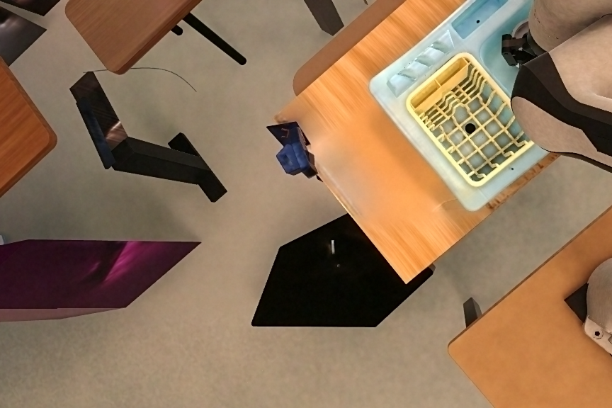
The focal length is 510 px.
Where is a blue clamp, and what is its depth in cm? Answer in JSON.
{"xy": [303, 161], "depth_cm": 84.9}
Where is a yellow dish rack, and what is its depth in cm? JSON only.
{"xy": [436, 86], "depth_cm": 82.7}
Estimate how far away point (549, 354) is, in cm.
86.3
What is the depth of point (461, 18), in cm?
82.1
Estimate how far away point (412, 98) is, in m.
0.806
